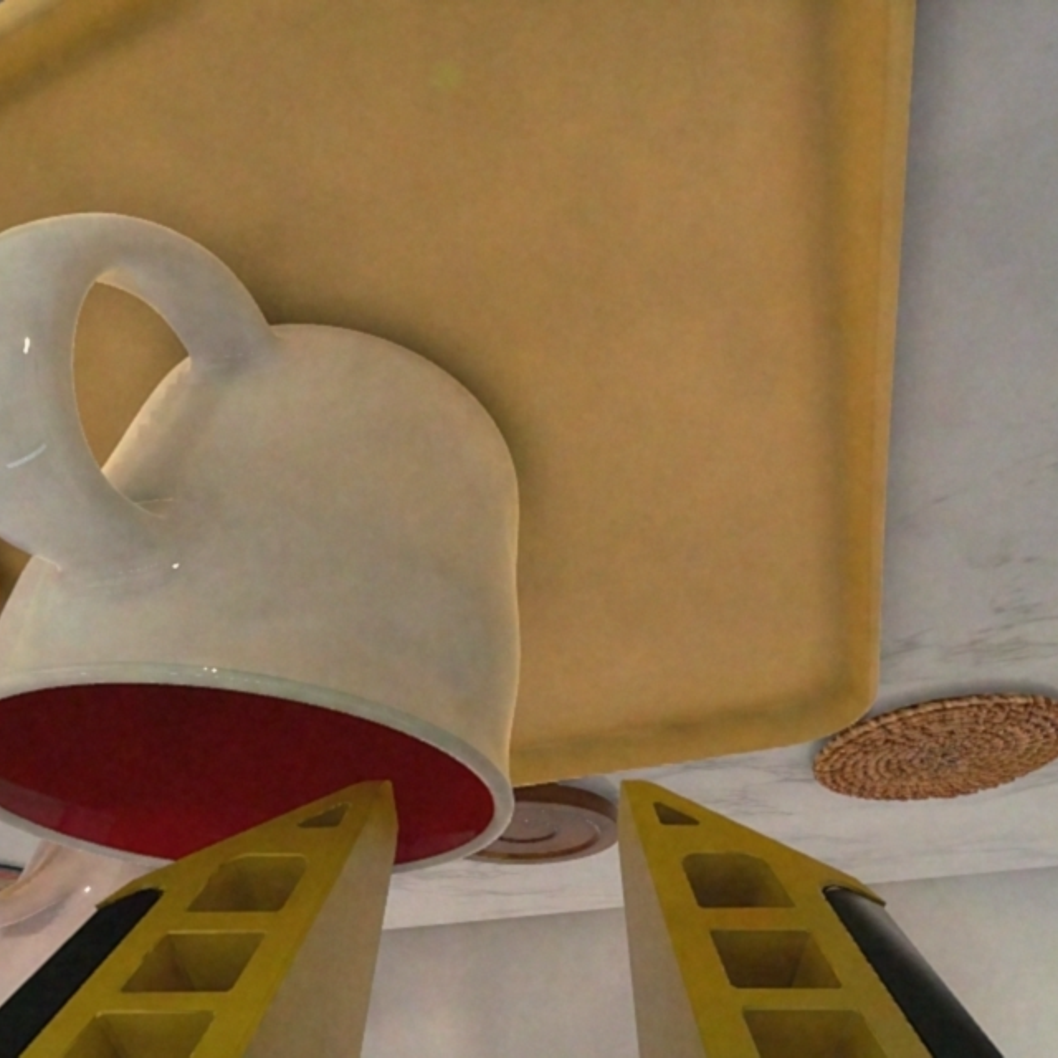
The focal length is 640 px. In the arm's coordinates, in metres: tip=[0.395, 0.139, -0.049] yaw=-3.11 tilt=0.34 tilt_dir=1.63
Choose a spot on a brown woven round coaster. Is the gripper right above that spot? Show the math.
Brown woven round coaster: pixel (926, 756)
Spot straight below the gripper: (510, 735)
Error right in the image ≈ 0.181 m
Error up in the image ≈ -0.174 m
Image right, in the arm's axes = (cos(yaw), sin(yaw)) = (cos(-3.11), sin(-3.11)) = (-1.000, -0.032)
Image up, in the arm's axes = (-sin(yaw), cos(yaw)) = (0.032, -1.000)
Move = error right × image right + error up × image up = 0.181 × (-1.000, -0.032) + (-0.174) × (0.032, -1.000) = (-0.187, 0.168) m
New position = tip + move = (0.395, 0.139) + (-0.187, 0.168) = (0.208, 0.307) m
Length of the move = √((-0.187)² + 0.168²) = 0.251 m
Lined up (within 0.02 m)? 0.251 ≥ 0.02, so no
